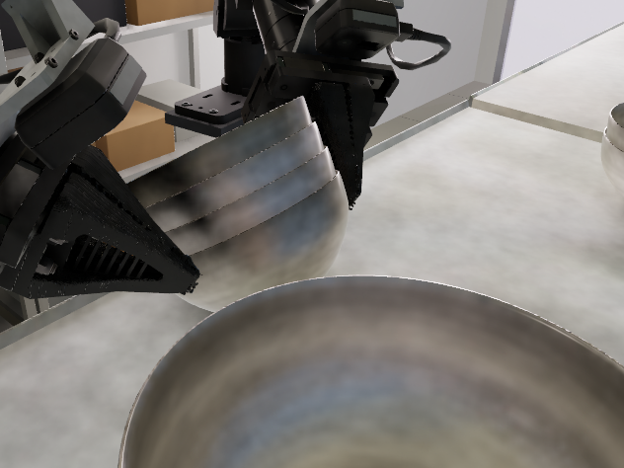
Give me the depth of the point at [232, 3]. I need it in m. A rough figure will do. 0.65
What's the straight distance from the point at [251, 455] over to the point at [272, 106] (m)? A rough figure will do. 0.30
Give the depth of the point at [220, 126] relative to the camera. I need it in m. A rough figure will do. 0.67
